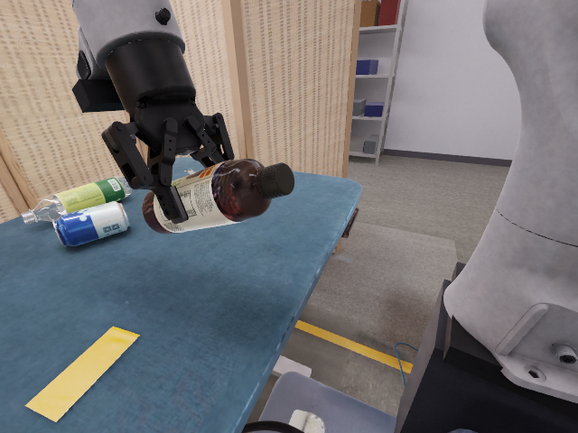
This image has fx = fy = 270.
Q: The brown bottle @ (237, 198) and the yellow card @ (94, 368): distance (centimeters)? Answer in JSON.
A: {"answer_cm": 27}
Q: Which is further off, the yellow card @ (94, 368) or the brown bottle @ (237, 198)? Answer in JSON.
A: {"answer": "yellow card"}
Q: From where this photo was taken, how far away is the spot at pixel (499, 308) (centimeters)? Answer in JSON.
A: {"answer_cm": 29}
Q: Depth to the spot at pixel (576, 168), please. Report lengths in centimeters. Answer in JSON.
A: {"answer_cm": 22}
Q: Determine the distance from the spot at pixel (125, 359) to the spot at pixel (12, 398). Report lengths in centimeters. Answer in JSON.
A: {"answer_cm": 11}
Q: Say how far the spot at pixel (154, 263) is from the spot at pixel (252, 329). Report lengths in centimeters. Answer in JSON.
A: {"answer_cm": 23}
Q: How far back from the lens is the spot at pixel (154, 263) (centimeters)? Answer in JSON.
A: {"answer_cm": 46}
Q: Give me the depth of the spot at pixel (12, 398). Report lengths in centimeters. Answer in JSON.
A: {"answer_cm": 27}
